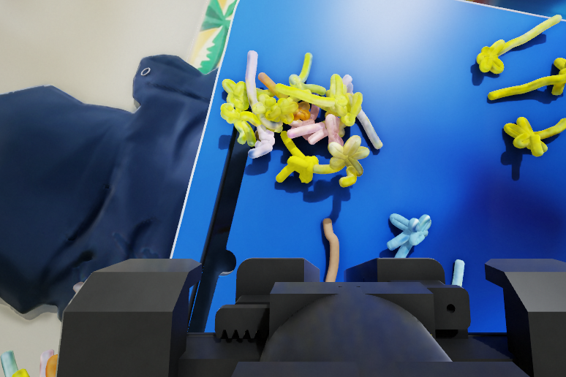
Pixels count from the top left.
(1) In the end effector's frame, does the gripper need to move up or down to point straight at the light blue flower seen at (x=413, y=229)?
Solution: up
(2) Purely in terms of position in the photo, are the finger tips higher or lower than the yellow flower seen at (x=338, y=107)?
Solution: lower
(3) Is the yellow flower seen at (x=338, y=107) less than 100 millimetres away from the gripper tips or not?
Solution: no
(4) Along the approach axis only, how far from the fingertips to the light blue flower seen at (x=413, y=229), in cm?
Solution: 3.3 centimetres
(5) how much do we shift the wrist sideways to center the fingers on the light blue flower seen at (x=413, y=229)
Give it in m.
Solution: 0.070 metres to the right
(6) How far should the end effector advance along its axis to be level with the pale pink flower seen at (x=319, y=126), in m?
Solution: 0.043 metres
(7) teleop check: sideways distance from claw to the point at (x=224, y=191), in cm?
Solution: 15.8 centimetres to the left
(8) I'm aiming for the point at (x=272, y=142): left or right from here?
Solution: left
